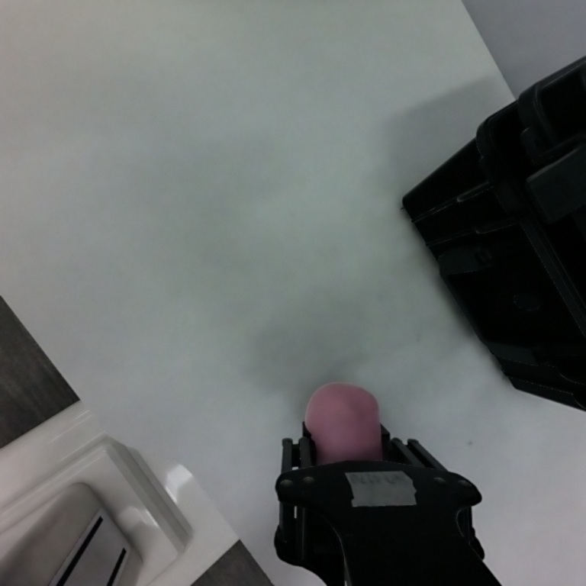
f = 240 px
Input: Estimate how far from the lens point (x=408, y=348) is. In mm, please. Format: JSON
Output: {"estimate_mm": 244}
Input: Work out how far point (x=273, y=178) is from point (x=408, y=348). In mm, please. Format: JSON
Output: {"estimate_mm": 214}
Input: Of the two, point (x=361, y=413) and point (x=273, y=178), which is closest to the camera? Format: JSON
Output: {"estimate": "point (x=361, y=413)"}
